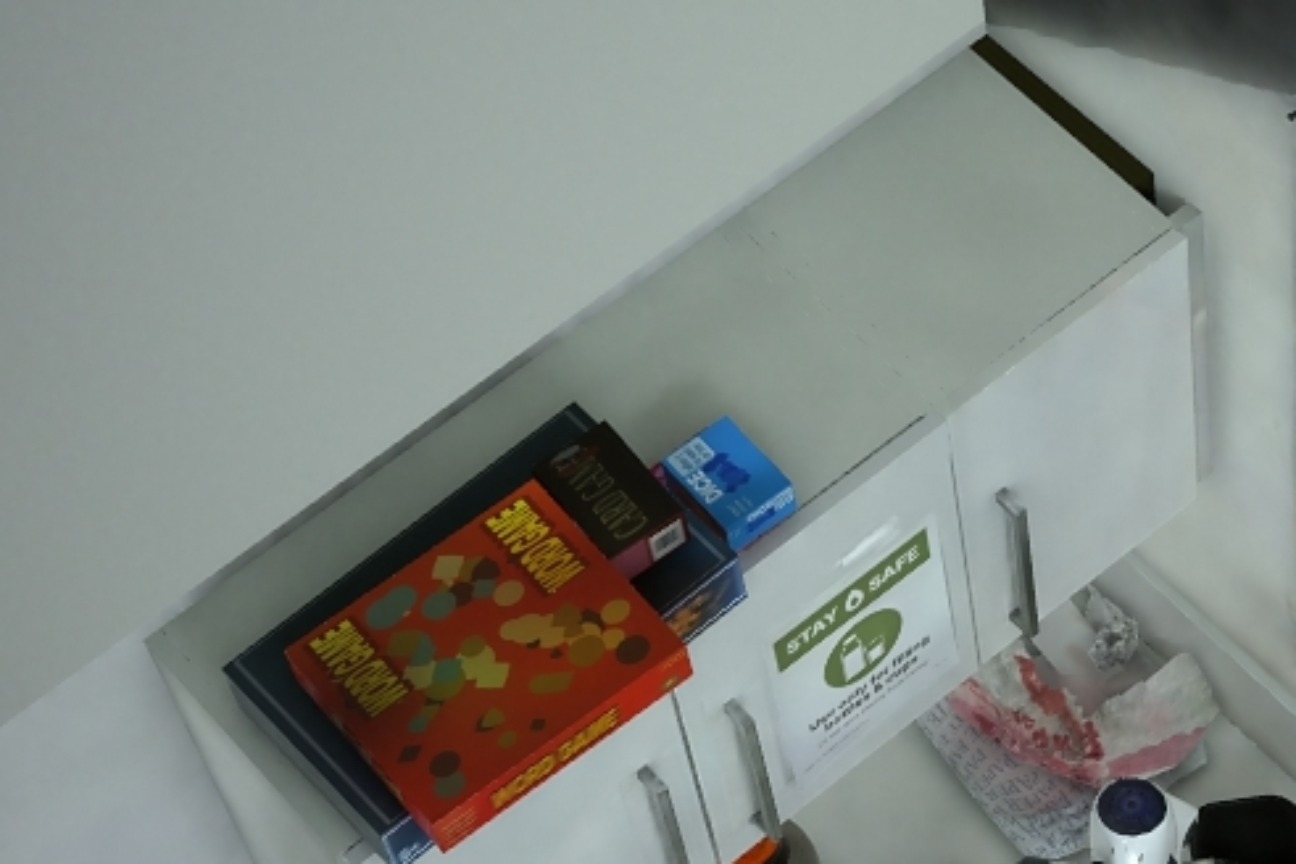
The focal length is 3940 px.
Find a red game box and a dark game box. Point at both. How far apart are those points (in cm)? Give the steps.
Red game box: at (520, 662), depth ≈ 340.7 cm
Dark game box: at (646, 507), depth ≈ 348.8 cm
Gap in the image plane ≈ 16.8 cm
Depth gap = 348.8 - 340.7 = 8.1 cm
Total distance = √(gap in the image plane² + depth gap²) = √(16.8² + 8.1²) = 18.7 cm
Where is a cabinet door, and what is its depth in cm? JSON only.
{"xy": [1089, 404], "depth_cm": 384.2}
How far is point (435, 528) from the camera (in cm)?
355.0
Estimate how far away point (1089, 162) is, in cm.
381.7
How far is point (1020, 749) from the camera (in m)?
4.408
